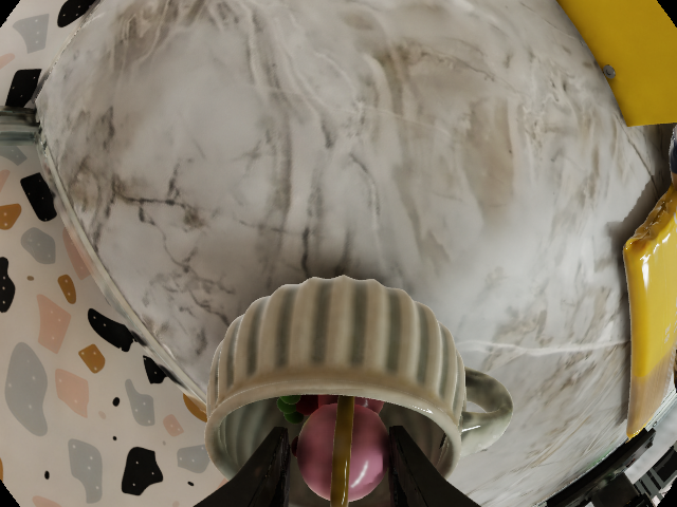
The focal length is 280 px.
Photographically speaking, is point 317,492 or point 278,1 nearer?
point 317,492

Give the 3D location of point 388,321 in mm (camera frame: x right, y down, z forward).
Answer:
(15, 20, 80)

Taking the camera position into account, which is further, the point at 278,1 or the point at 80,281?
the point at 80,281

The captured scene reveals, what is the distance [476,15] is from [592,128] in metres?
0.09

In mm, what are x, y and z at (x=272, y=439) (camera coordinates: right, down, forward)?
(-21, 58, 72)

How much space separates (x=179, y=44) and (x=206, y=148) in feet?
0.22

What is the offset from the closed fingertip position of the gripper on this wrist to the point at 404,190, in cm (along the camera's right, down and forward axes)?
(2.9, -9.2, 3.6)

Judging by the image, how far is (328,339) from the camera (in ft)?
0.24

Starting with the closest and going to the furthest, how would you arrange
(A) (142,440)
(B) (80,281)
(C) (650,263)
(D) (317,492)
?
(D) (317,492)
(C) (650,263)
(A) (142,440)
(B) (80,281)

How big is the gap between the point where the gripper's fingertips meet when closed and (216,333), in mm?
93

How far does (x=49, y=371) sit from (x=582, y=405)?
1.361 ft

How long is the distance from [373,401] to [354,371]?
34 mm

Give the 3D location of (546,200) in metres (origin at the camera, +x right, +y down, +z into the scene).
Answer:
(0.108, -0.028, 0.116)

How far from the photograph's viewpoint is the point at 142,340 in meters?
0.19

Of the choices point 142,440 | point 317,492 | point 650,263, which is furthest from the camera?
point 142,440

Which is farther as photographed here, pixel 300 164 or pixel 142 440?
pixel 142 440

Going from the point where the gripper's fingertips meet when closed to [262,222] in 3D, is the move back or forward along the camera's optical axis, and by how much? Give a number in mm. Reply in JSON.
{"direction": "forward", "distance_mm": 43}

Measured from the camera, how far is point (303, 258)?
129mm

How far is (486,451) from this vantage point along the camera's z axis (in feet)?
0.53

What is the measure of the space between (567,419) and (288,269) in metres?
0.26

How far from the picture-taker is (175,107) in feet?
0.37

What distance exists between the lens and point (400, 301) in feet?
0.30

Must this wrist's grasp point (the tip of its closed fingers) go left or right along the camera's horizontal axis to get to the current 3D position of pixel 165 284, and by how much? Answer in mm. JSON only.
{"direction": "left", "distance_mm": 98}

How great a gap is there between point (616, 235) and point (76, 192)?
0.35 m

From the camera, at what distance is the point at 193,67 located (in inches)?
4.24

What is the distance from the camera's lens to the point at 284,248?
5.06 inches

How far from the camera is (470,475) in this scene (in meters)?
0.17
